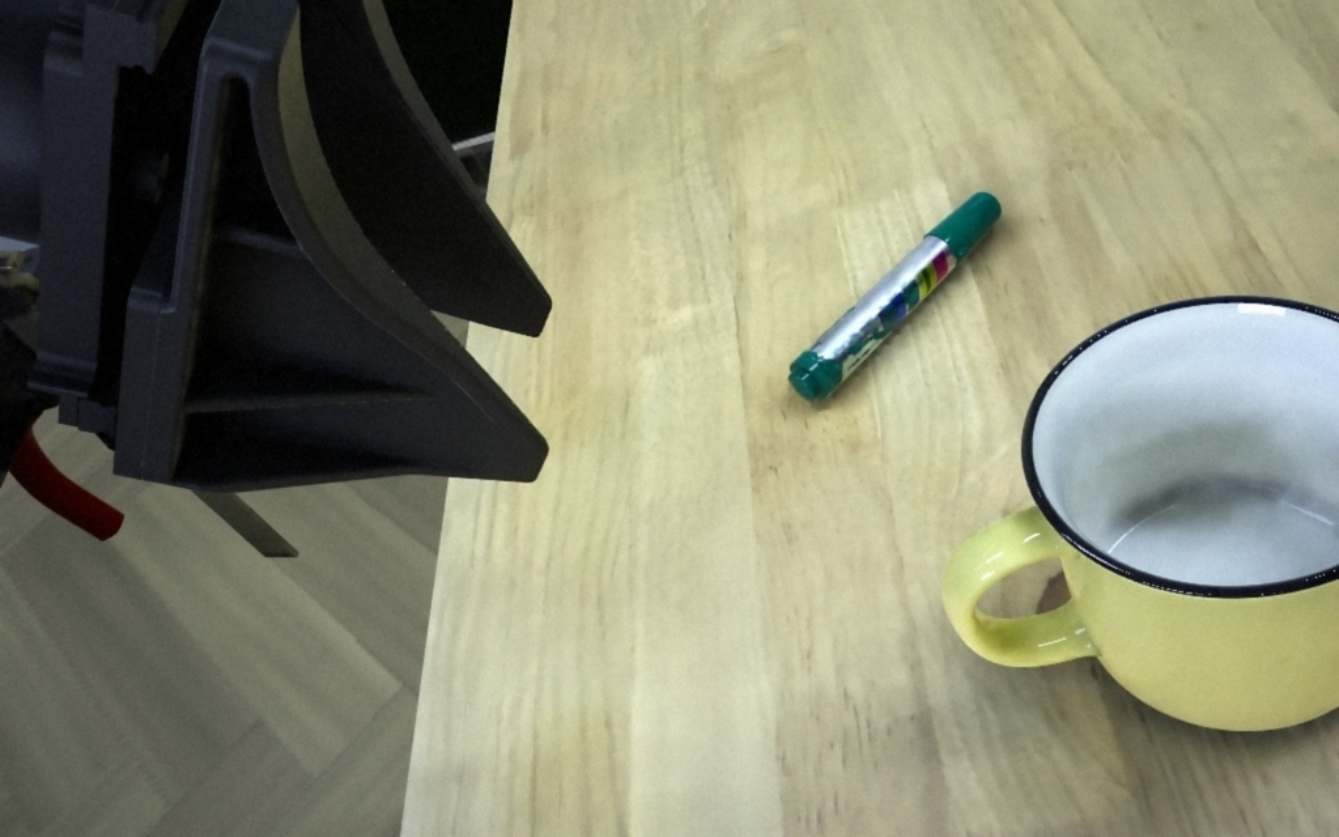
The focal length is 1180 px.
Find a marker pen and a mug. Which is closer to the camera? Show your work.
Marker pen: pixel (870, 322), depth ~ 46.6 cm
Mug: pixel (1187, 510), depth ~ 36.9 cm
Compare the depths: 36.9 < 46.6
Closer: mug
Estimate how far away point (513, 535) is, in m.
0.486
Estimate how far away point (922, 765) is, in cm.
35.9
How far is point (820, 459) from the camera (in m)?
0.452
